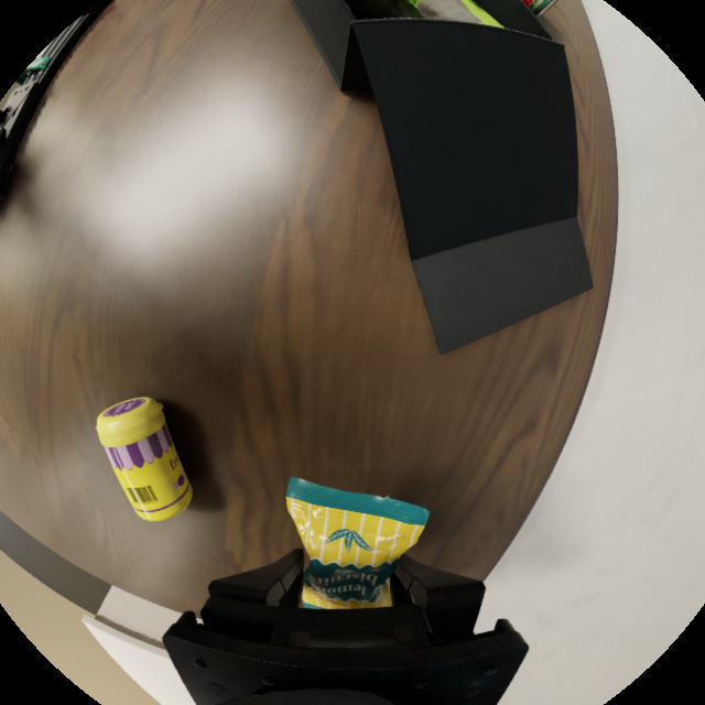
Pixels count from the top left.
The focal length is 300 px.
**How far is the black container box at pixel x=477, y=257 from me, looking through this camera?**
approximately 22.0 centimeters

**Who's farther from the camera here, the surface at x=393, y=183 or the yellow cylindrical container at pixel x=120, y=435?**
the surface at x=393, y=183

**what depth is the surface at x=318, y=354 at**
approximately 22.2 centimeters

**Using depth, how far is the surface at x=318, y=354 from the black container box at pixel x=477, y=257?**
approximately 15.0 centimeters

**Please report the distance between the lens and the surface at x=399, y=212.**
approximately 20.9 centimeters

